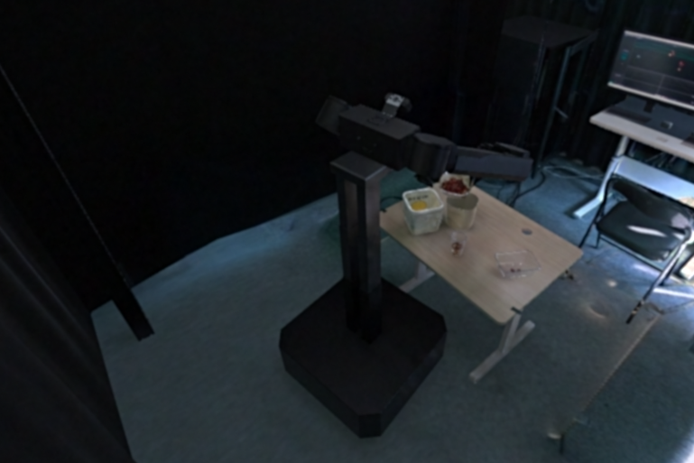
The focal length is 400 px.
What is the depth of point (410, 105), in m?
1.334
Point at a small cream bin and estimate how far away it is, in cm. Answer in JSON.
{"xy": [457, 211], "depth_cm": 183.5}
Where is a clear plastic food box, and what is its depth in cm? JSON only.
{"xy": [503, 260], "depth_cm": 170.9}
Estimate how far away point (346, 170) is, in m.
1.289
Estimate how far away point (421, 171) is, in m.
1.209
